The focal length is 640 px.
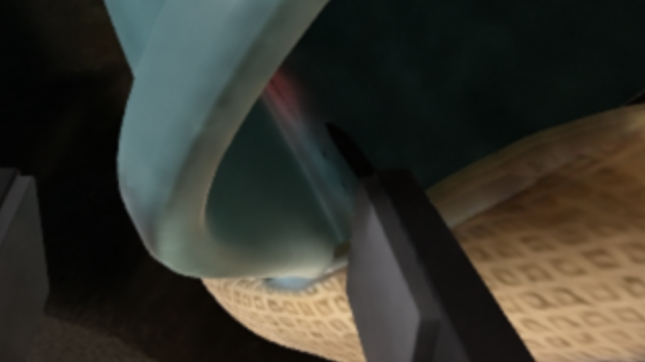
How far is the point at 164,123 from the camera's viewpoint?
86mm

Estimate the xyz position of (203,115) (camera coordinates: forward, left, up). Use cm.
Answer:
(8.2, 1.6, 0.9)

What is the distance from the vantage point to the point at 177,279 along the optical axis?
413 mm

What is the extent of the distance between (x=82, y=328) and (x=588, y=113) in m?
0.311

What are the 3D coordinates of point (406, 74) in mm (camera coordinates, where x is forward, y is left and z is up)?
(417, -49, 68)

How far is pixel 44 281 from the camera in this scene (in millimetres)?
118

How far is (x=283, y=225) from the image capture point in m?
0.220

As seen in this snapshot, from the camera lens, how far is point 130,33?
0.129m

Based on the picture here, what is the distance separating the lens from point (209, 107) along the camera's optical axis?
0.081 meters

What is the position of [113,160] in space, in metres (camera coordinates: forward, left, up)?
(0.413, 0.141, 0.014)

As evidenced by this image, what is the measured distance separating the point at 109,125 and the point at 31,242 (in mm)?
326

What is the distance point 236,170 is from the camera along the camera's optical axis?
0.689ft

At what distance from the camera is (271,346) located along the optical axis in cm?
40.9

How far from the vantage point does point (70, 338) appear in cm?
36.7

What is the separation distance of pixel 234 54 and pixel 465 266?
47 mm
